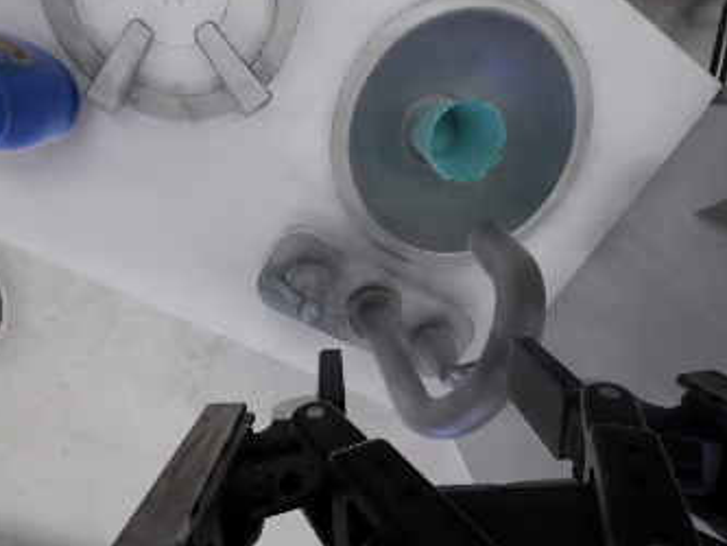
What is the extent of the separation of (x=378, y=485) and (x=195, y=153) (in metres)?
0.262

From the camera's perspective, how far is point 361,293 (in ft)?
1.084

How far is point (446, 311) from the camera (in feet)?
1.158

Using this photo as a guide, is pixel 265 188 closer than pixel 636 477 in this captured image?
No

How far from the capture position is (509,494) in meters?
0.092

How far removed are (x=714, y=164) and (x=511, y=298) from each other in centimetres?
20.4

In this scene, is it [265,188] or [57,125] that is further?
[265,188]

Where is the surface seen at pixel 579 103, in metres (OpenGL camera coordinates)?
(0.130, 0.102, -0.326)

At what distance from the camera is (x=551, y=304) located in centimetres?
38.3

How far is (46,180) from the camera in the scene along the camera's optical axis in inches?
11.47

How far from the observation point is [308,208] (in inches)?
12.80

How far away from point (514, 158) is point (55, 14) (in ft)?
0.959

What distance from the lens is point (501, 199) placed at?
0.376m

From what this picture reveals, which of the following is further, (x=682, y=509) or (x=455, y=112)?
(x=455, y=112)

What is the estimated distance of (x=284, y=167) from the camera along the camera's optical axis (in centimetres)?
31.3

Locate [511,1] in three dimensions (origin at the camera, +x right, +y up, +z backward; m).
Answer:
(0.081, 0.149, -0.298)

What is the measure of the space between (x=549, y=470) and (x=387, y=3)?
0.289 metres
